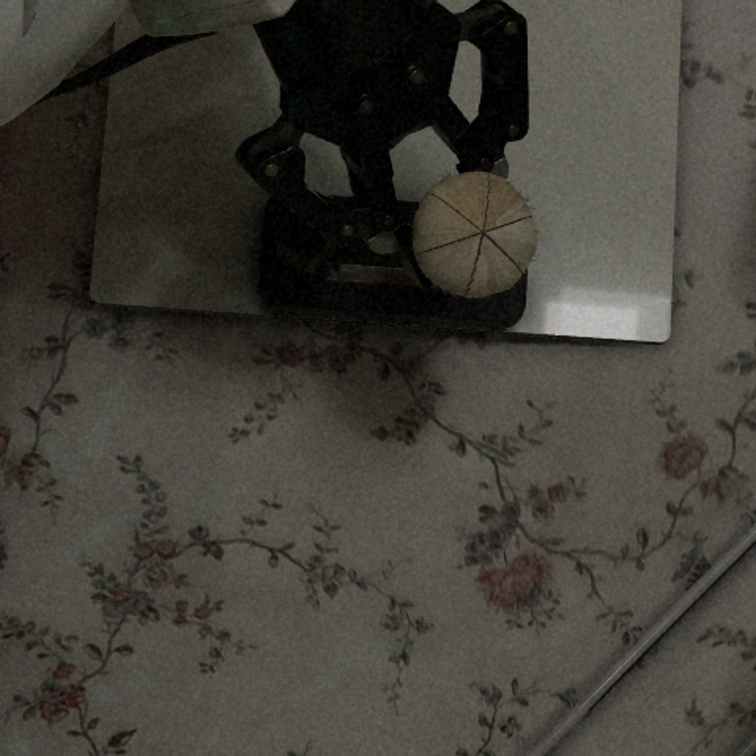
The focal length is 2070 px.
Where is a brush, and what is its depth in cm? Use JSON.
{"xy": [487, 235], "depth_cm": 88.0}
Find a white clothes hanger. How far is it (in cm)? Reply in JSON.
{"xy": [660, 629], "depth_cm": 105.5}
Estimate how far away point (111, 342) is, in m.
1.07
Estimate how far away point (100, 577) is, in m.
1.04
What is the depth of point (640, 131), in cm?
110.4
